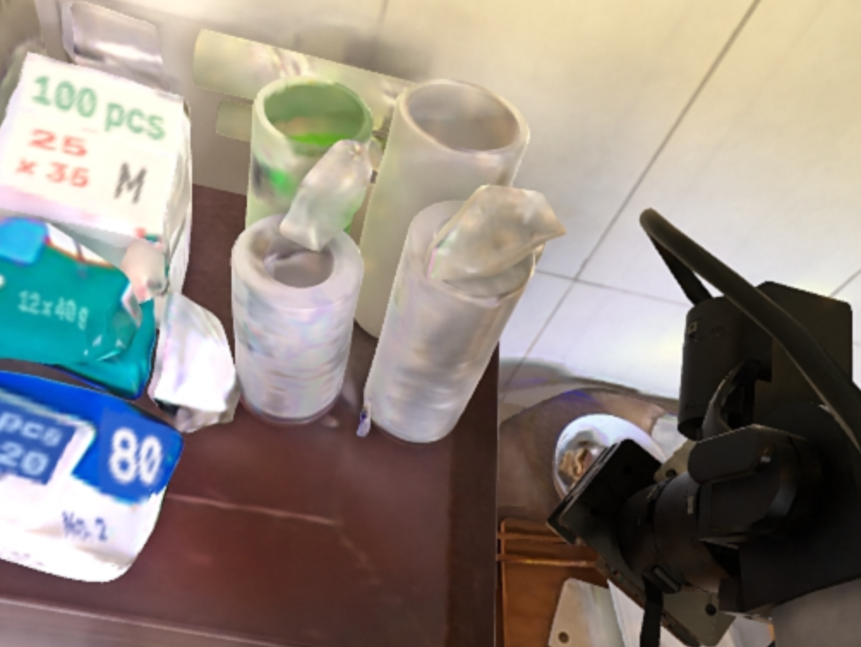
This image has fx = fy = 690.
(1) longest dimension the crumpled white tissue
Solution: About 8.2cm.
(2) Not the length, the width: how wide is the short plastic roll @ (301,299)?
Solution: About 7.0cm.
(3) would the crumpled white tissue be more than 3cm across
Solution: Yes.
